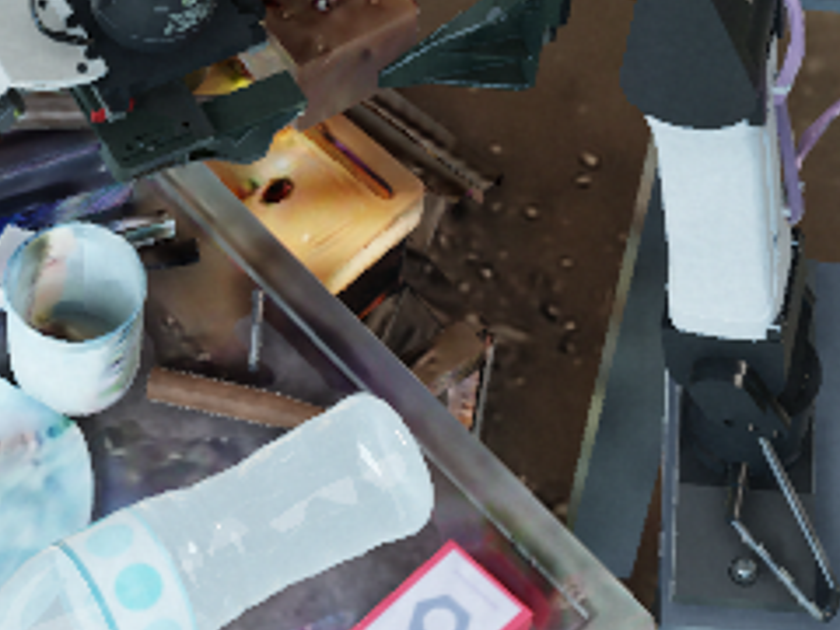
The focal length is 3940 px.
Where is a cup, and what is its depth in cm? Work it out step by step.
Position in the image: (78, 316)
Opposite edges: (7, 320), (142, 320)
Span in the image = 142 − 7 = 135 px
Real span ≈ 6.7 cm
Distance from the camera = focal length × real span / span in the image = 3940 × 6.7 / 135 = 195.5 cm
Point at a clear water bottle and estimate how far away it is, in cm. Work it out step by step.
Position in the image: (218, 551)
Opposite edges: (166, 494), (230, 622)
Span in the image = √((230 − 166)² + (622 − 494)²) = 143 px
Real span ≈ 7.1 cm
Distance from the camera = focal length × real span / span in the image = 3940 × 7.1 / 143 = 195.6 cm
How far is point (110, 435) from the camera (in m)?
2.049
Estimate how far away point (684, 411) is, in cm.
207.9
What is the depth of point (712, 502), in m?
2.061
